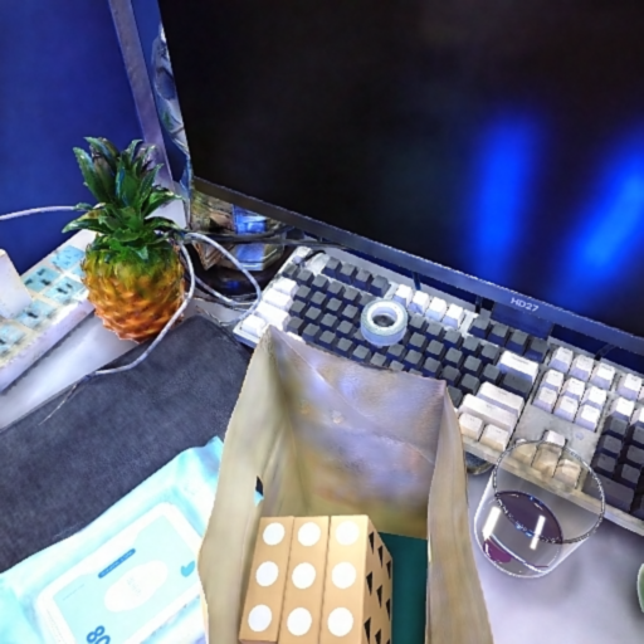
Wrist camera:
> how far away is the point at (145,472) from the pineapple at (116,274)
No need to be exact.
0.18 metres
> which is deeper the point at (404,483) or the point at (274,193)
the point at (274,193)
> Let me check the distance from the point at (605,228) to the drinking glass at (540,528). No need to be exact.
0.26 metres
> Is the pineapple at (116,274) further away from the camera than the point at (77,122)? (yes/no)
no
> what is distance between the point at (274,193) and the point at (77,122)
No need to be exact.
0.32 metres
